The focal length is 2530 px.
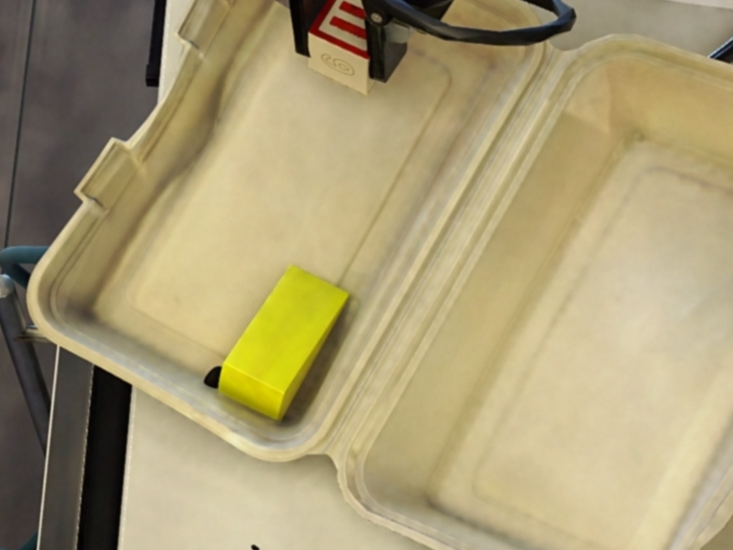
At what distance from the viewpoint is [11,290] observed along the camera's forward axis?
3.974 feet

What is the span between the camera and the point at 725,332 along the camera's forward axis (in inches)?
41.33

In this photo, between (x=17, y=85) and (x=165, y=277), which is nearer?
(x=165, y=277)

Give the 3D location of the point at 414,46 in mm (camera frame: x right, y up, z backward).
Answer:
(22, 102, -1129)

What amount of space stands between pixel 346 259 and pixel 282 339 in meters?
0.050

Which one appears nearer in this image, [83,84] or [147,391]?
[147,391]

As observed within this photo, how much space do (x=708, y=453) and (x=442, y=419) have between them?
0.376ft

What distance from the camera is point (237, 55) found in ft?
3.699

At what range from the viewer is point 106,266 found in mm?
1099

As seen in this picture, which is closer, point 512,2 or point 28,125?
point 512,2

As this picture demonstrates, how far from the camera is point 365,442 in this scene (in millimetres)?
1048

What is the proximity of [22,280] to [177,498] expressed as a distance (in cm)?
28.6

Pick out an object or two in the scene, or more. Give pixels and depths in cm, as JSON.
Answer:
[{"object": "yellow block", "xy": [269, 358], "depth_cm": 106.7}]

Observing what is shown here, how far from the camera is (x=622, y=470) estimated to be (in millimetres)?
1043

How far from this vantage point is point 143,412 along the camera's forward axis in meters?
1.090

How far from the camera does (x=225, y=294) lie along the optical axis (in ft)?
3.598

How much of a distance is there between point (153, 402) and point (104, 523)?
72mm

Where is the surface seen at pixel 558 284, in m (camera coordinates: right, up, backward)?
(0.083, -0.004, -1.089)
